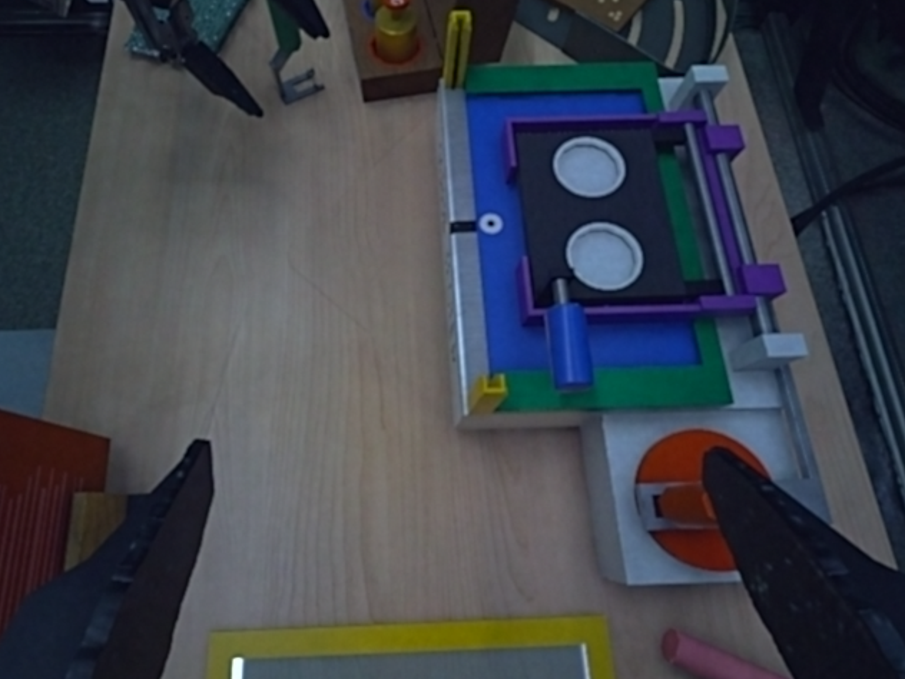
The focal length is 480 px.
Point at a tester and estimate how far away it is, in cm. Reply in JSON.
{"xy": [657, 178], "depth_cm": 32.3}
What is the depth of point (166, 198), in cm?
41.1
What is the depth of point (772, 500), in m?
0.078
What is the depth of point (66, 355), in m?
0.371
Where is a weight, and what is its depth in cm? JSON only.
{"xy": [403, 32], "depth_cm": 39.5}
